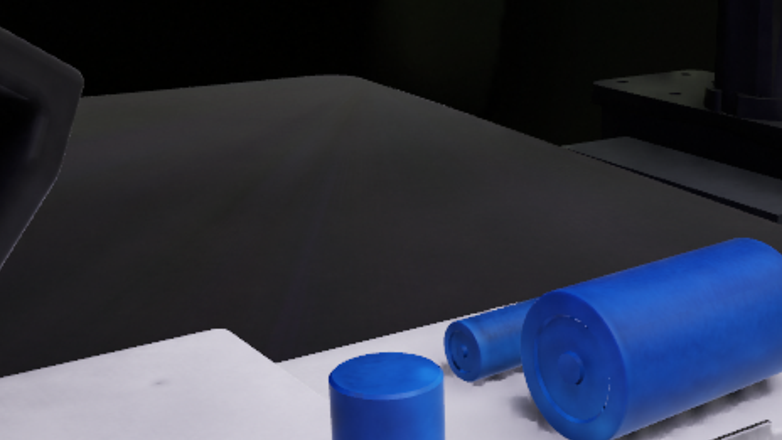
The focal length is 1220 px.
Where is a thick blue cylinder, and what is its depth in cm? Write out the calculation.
Location: (642, 346)
Endpoints: (637, 266), (693, 407)
Size in pixels = sqrt((693 - 637)^2 + (407 - 266)^2) = 152 px
Physical size: about 3.2 cm
Distance = focal length * physical size / size in pixels = 1220 * 3.2 / 152 = 25.7 cm
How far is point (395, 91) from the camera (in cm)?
69.3
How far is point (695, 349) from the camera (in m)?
0.251
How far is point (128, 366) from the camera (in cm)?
26.5
